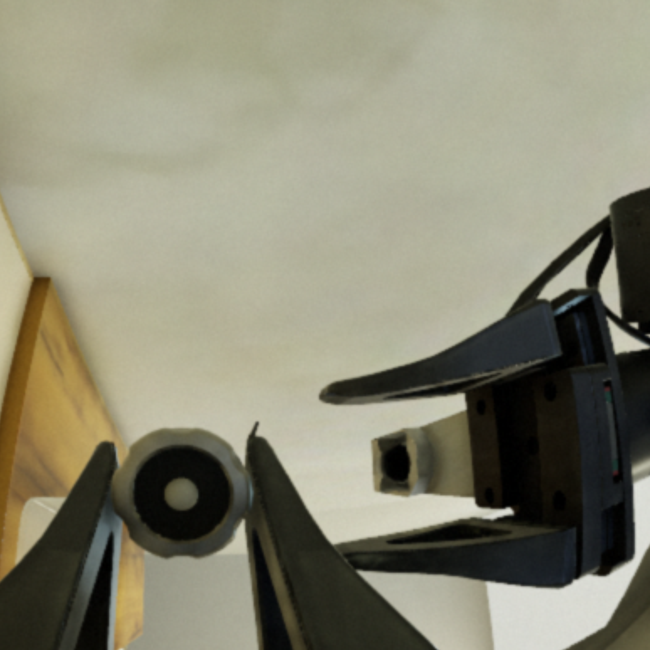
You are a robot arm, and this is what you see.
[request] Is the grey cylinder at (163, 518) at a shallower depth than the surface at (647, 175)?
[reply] yes
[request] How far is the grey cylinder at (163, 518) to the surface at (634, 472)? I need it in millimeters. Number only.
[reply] 166
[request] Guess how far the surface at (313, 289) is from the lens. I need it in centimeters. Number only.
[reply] 40.6
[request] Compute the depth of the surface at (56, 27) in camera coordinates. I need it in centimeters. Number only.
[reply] 17.1
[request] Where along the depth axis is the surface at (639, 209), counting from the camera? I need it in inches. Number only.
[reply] 7.1
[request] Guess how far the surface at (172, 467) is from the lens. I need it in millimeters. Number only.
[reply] 81
